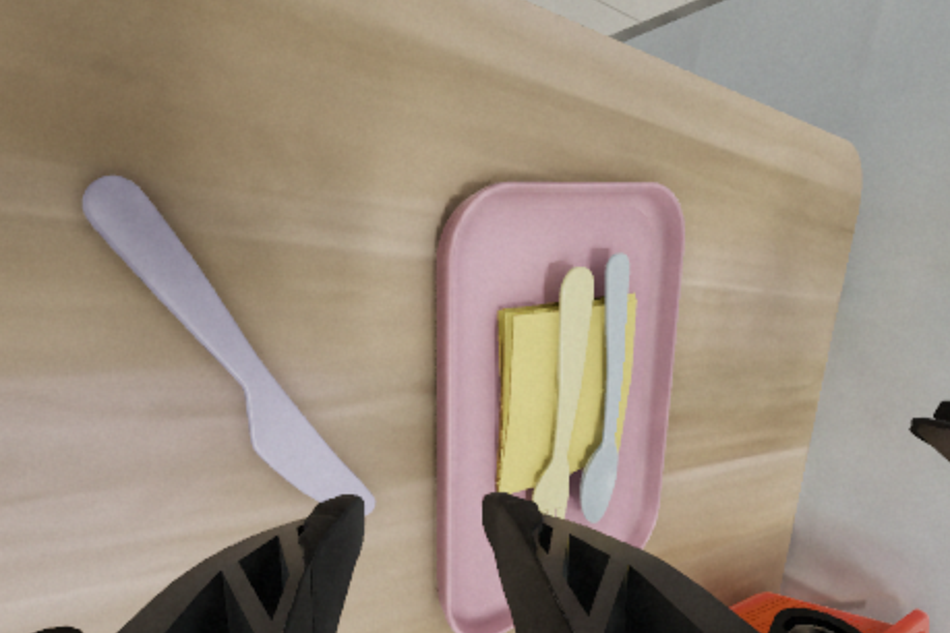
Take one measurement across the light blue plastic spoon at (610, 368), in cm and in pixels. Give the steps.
Actual span ≈ 16.0 cm
Opposite edges: (593, 523), (624, 254)
Span in the image = sqrt((624 - 593)^2 + (523 - 254)^2) = 271 px
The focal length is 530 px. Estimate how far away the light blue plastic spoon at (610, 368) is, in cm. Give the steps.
Distance from the camera = focal length * actual span / span in the image = 530 * 16.0 / 271 = 31.3 cm
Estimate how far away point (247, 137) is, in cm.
19.7
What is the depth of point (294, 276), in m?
0.215
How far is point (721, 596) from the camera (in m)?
0.451
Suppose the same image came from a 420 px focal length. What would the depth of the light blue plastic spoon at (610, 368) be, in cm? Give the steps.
Distance from the camera = focal length * actual span / span in the image = 420 * 16.0 / 271 = 24.8 cm
